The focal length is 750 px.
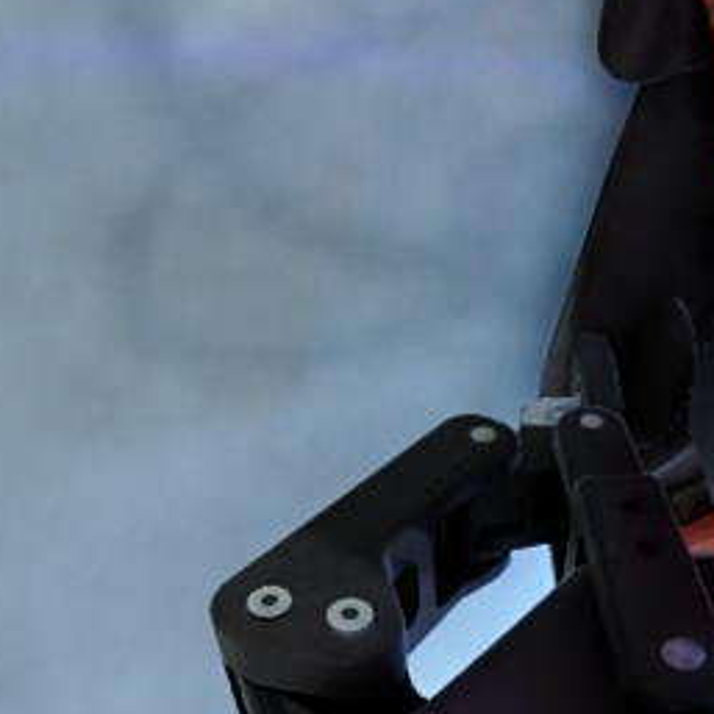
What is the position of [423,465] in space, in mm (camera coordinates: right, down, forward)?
(10, 16, 111)

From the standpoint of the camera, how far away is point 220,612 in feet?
0.280

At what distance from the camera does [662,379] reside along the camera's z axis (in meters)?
0.148

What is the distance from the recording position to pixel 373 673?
3.14 inches

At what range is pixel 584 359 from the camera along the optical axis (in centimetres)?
14.6

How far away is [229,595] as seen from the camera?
8.8cm

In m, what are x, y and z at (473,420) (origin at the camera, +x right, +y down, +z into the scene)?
(0.019, 0.010, 0.122)

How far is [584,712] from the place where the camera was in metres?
0.070

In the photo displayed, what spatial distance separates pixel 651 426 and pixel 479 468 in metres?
0.057

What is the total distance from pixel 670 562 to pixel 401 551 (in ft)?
0.118

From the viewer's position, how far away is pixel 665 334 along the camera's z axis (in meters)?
0.153

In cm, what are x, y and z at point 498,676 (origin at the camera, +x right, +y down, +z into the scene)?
(1.4, 3.5, 7.6)

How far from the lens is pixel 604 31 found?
0.146 metres

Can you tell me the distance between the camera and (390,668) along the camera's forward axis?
81mm
